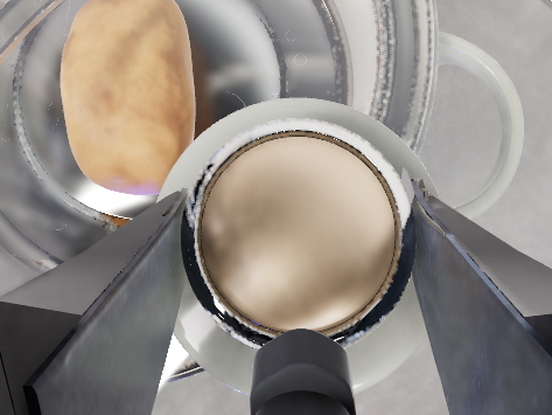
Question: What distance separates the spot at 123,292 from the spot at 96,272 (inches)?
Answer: Around 0.2 inches

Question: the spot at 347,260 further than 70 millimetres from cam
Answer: Yes

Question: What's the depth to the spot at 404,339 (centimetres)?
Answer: Around 13.9 centimetres

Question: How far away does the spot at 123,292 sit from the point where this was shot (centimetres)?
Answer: Around 9.3 centimetres

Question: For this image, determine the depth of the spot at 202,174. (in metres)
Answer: Around 0.119 metres

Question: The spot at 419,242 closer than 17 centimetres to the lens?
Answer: Yes

